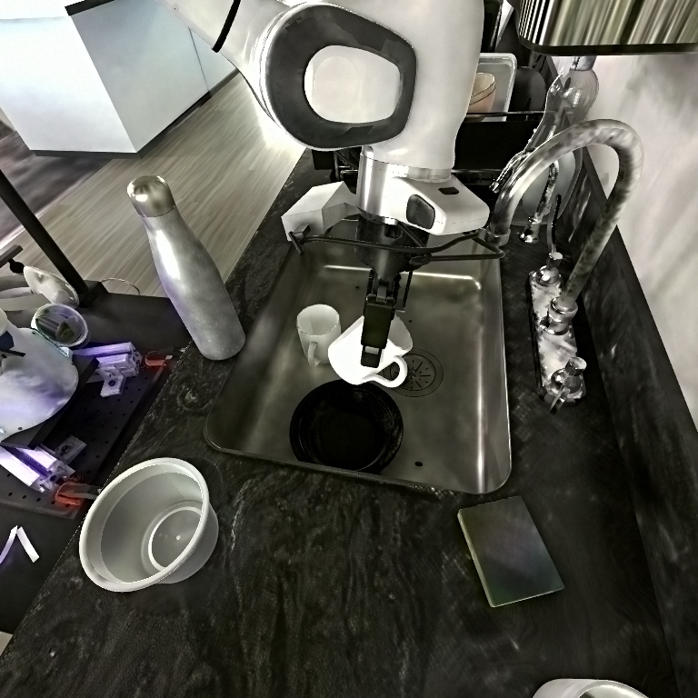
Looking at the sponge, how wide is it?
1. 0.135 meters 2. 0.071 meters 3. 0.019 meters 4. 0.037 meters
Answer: 2
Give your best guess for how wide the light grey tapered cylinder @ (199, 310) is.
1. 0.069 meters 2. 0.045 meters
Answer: 1
